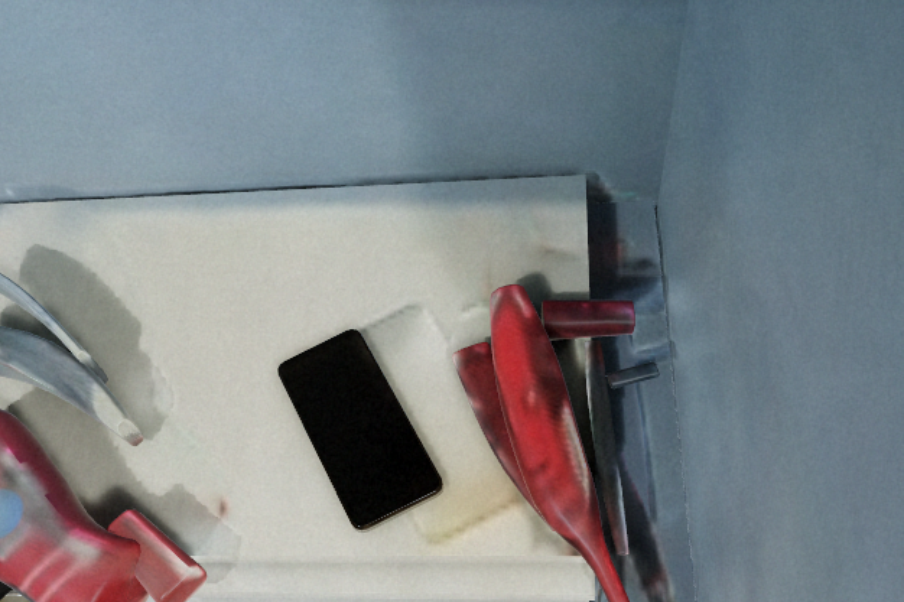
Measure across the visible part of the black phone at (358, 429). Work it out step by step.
Actual size ≈ 6.8 cm
Opposite edges: (315, 451), (402, 408)
Size in the image = sqrt((402 - 315)^2 + (451 - 408)^2) = 97 px
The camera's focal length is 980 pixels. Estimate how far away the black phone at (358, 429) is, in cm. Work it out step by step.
Distance = focal length * actual size / size in the image = 980 * 6.8 / 97 = 68.7 cm
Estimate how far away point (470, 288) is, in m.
0.73
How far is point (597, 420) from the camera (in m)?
0.66
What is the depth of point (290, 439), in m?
0.70
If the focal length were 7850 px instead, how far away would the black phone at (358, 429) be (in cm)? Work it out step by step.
Distance = focal length * actual size / size in the image = 7850 * 6.8 / 97 = 550.3 cm
